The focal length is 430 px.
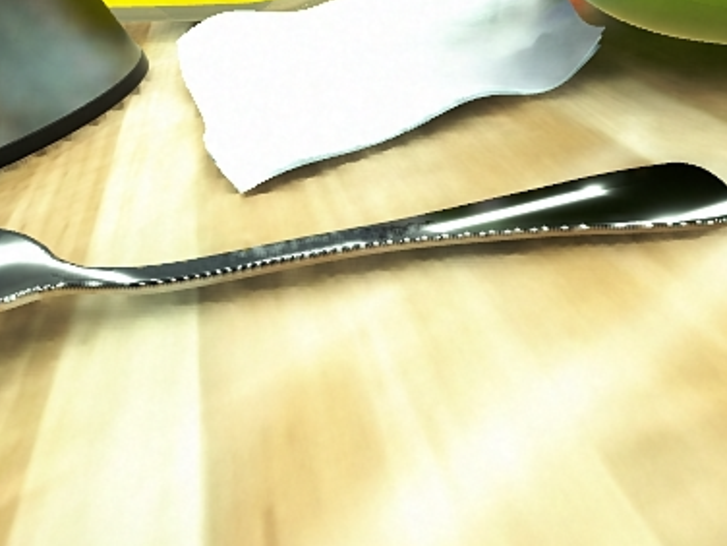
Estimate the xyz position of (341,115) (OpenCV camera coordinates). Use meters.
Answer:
(-0.003, -0.051, 0.136)

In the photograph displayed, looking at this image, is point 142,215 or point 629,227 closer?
point 629,227

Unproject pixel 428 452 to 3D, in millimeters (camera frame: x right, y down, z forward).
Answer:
(11, 25, 62)

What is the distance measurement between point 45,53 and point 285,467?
18.0 cm

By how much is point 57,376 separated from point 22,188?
9.4 centimetres

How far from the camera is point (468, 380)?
67 millimetres

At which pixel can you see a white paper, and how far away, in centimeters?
(277, 76), 16.8 centimeters

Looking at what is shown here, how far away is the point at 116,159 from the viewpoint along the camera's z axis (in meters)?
0.160

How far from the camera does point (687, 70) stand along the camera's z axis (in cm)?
10.9

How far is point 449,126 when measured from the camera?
0.399 ft

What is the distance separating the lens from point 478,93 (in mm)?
121

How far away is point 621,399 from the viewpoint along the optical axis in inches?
2.26

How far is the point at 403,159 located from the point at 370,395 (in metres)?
0.068

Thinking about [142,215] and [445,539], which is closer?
[445,539]

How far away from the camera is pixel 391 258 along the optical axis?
0.091 meters

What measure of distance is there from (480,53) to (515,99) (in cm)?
3.6

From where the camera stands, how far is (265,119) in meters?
0.147
